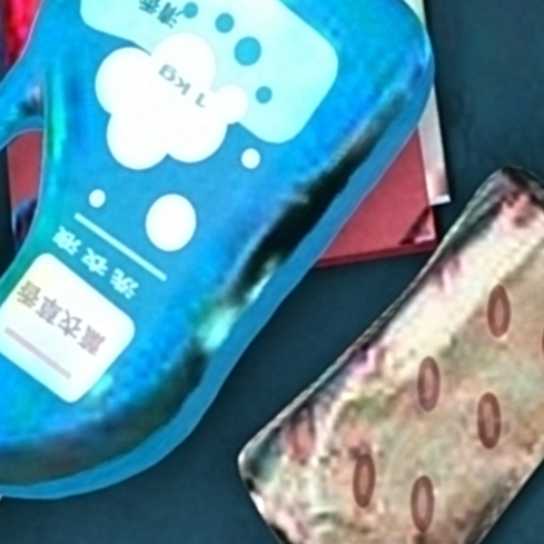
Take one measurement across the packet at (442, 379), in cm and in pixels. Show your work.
Real size ≈ 7.8 cm
Edges: (377, 320), (537, 465)
Size in the image = √((537 − 377)² + (465 − 320)²) = 216 px
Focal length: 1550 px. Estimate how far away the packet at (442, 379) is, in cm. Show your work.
Depth = focal length × real size ÷ size in the image = 1550 × 7.8 ÷ 216 = 56.0 cm
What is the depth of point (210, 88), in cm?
53.4
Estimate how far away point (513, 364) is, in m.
0.556
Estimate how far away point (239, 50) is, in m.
0.535
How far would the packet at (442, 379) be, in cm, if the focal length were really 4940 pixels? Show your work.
Depth = focal length × real size ÷ size in the image = 4940 × 7.8 ÷ 216 = 178.4 cm
